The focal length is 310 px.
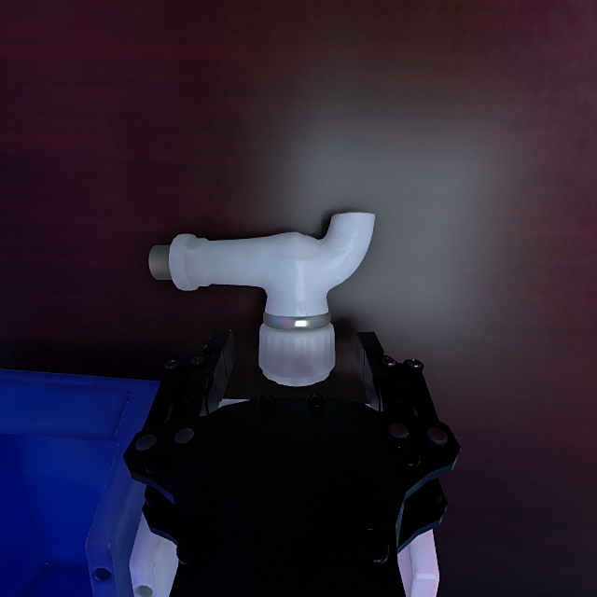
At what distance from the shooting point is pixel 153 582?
0.405 feet

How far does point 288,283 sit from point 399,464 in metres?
0.085

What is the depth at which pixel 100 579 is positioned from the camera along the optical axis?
124mm

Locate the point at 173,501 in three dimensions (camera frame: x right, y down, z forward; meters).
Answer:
(-0.029, 0.048, 0.074)

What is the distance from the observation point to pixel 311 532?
0.065 m

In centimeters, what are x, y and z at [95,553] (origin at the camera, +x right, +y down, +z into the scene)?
(-7.8, 9.8, 12.0)

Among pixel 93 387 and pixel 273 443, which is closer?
pixel 273 443

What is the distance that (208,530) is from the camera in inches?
2.60

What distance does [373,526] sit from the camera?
0.215 ft

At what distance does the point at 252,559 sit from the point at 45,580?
27.6 cm

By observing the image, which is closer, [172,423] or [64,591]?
[172,423]

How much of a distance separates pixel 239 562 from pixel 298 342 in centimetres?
8.7

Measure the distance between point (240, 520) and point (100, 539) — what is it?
0.094 m

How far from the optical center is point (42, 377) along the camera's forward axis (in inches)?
6.07

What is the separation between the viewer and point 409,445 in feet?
0.275

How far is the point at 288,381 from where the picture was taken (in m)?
0.146

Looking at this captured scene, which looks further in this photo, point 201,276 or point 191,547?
point 201,276
